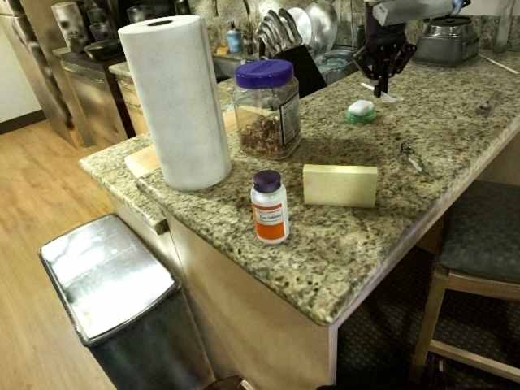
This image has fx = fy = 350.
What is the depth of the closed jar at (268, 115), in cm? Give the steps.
Real span: about 14.3 cm
Edges: (265, 88), (275, 159)
Span in pixels = sqrt((275 - 265)^2 + (159 - 88)^2) = 72 px
Distance from the camera = focal length * real span / span in pixels = 350 * 14.3 / 72 = 69.5 cm
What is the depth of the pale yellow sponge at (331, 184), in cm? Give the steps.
Real span: about 11.3 cm
Edges: (303, 183), (375, 187)
Span in pixels = sqrt((375 - 303)^2 + (187 - 183)^2) = 72 px
Distance from the camera = focal length * real span / span in pixels = 350 * 11.3 / 72 = 54.9 cm
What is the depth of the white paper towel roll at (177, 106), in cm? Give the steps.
Real span: about 30.0 cm
Edges: (159, 17), (194, 190)
Span in pixels = sqrt((194 - 159)^2 + (190 - 17)^2) = 177 px
Distance from the camera = focal length * real span / span in pixels = 350 * 30.0 / 177 = 59.3 cm
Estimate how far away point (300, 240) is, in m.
0.520
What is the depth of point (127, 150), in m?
1.101
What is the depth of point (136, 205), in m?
0.844
